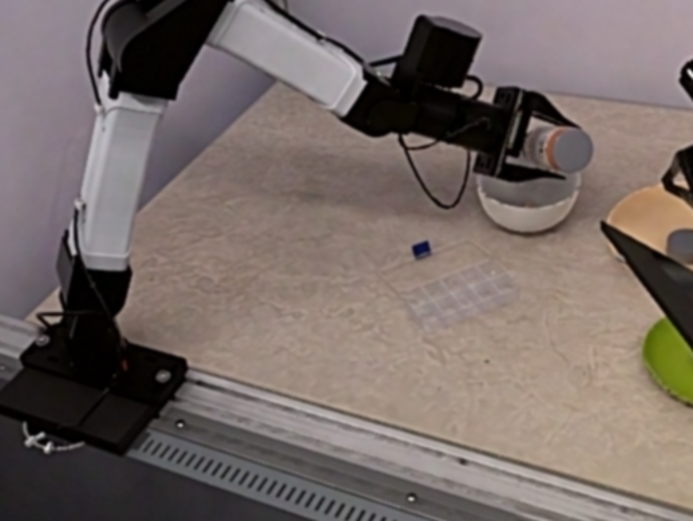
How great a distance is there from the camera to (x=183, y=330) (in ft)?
3.834

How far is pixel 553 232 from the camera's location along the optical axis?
123.2cm

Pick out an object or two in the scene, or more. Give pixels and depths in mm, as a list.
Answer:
- clear plastic pill container (438,288): 1159 mm

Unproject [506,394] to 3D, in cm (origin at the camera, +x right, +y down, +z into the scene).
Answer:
(16.8, 14.1, 101.9)

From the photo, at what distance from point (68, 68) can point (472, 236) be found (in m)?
0.581

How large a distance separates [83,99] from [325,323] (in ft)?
1.611

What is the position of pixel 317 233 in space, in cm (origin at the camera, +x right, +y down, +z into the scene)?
(-3.8, -3.5, 129.3)

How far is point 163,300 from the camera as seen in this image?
1.219 m

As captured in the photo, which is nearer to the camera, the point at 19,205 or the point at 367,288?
the point at 367,288

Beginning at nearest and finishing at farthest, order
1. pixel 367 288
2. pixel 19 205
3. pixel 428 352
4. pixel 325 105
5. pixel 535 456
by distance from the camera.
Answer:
pixel 535 456
pixel 325 105
pixel 428 352
pixel 367 288
pixel 19 205

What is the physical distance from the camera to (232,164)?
1.462 meters

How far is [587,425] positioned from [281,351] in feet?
1.162

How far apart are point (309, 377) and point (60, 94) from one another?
54.0 centimetres

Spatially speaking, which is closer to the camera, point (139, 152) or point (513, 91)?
point (139, 152)

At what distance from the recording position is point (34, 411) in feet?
3.477

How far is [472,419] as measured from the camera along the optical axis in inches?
39.23

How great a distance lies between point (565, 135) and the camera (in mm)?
1086

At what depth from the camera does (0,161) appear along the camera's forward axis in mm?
1238
